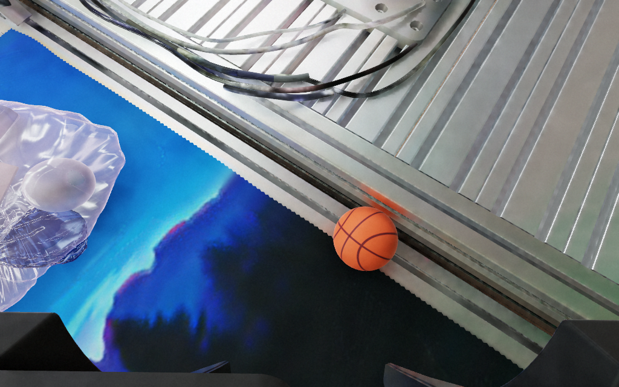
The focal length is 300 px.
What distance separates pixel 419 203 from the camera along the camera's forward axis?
26.3 cm

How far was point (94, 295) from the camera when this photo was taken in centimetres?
30.5

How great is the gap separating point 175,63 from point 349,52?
18.9cm

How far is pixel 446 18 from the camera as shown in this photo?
33.6cm

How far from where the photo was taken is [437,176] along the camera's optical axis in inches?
10.70

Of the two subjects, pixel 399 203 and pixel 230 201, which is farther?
pixel 230 201

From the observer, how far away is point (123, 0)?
1.106 ft

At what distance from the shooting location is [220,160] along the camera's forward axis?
358 mm

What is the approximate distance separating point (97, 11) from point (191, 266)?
0.945 feet

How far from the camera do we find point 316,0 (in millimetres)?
344

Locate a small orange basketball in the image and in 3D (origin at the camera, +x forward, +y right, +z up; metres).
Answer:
(370, 245), at (0.264, 0.054, -0.046)

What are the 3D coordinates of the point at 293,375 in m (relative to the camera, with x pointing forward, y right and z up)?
(0.282, -0.015, -0.173)

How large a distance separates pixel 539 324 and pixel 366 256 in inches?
7.92

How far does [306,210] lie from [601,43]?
14.62 inches

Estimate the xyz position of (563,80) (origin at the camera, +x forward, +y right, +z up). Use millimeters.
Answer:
(320, 274, 122)

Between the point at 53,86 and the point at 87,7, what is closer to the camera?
the point at 87,7

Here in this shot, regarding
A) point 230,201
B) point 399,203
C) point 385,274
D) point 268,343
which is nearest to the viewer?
point 399,203

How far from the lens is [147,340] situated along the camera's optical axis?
0.292m
